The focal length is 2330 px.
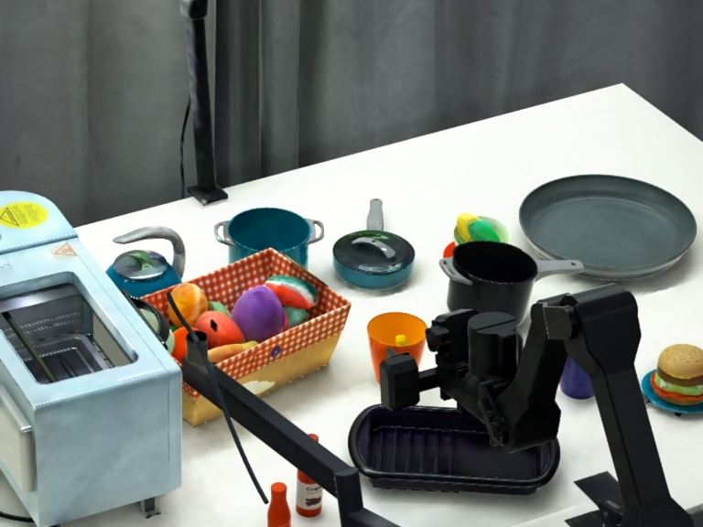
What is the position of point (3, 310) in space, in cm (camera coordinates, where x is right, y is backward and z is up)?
(-41.5, -277.5, -5.6)

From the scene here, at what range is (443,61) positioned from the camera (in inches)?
158.97

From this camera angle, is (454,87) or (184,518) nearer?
(184,518)

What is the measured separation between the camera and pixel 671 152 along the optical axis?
3526 millimetres

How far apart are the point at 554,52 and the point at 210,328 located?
1426 millimetres

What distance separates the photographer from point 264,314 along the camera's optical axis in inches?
115.59

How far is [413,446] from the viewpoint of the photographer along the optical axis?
2881 mm

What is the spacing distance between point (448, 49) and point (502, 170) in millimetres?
640

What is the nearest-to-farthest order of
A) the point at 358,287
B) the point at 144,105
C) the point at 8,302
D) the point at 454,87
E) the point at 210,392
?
the point at 210,392 < the point at 8,302 < the point at 358,287 < the point at 144,105 < the point at 454,87

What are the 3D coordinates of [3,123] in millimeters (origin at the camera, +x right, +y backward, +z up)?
(-557, -3724, 223)

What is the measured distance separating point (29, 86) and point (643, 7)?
1150 millimetres

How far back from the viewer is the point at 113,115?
12.370 ft

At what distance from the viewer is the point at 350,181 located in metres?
3.418

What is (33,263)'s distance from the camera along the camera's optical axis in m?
2.833

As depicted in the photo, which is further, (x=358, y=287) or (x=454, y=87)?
(x=454, y=87)

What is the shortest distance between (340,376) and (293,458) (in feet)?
2.444

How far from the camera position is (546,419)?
2646 millimetres

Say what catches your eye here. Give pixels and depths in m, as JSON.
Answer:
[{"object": "frying pan lid", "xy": [360, 244], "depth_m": 3.223}, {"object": "black pot", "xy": [481, 288], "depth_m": 3.049}, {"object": "large grey frying pan", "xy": [608, 210], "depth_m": 3.362}]
